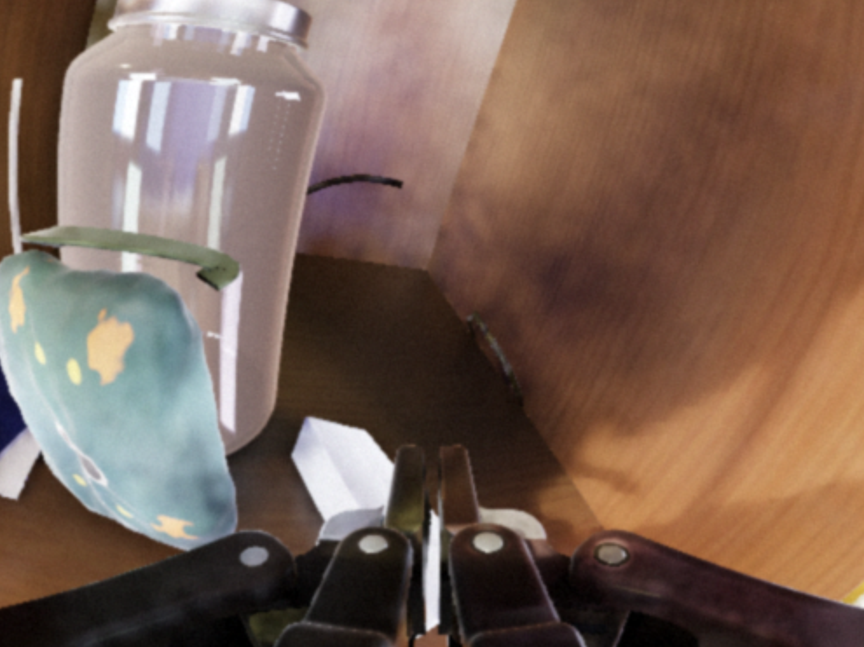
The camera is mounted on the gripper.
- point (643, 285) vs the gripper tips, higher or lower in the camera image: Higher
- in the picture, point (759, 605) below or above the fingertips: Below
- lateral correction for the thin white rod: Left
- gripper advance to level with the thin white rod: 2 cm
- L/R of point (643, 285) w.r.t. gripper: Right
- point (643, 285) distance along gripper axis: 8 cm
